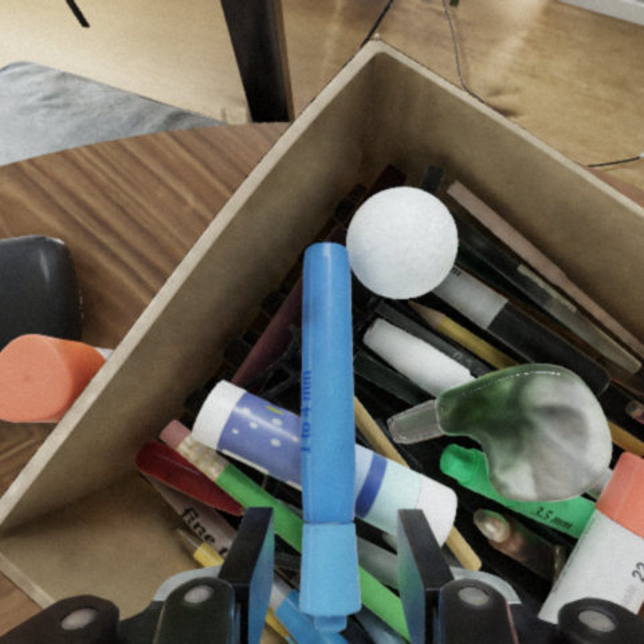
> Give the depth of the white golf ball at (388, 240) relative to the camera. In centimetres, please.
16.0 cm
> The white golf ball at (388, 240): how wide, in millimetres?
41 mm
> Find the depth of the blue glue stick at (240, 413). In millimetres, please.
160 mm
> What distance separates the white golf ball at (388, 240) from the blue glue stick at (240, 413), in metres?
0.078 m
